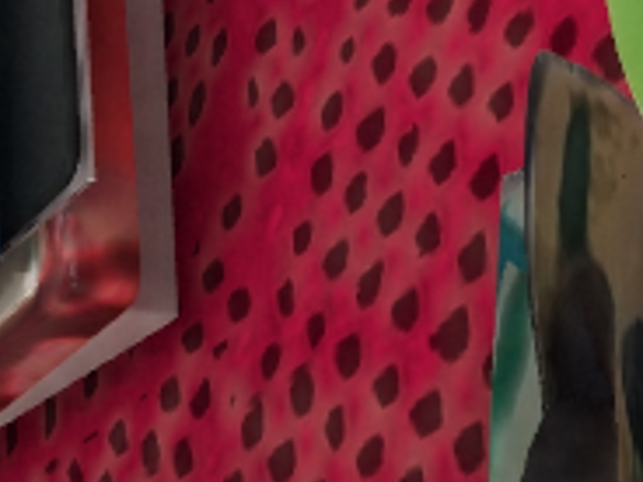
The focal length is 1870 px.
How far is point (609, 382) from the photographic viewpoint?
235 mm

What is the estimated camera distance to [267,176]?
15.50 inches

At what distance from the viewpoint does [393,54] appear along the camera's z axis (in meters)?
0.361

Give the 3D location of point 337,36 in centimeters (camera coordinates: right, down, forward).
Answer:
(0.3, -4.2, 37.9)

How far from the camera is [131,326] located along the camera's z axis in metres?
0.416

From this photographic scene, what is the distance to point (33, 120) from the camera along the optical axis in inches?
15.56

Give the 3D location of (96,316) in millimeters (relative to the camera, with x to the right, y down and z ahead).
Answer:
(-47, 15, 393)

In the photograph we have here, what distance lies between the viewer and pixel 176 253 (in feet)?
1.382

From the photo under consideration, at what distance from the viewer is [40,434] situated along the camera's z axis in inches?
18.27

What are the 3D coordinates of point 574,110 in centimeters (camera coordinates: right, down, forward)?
(3.5, -1.8, 25.3)

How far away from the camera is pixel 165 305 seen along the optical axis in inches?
16.21

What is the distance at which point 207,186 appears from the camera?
414 millimetres
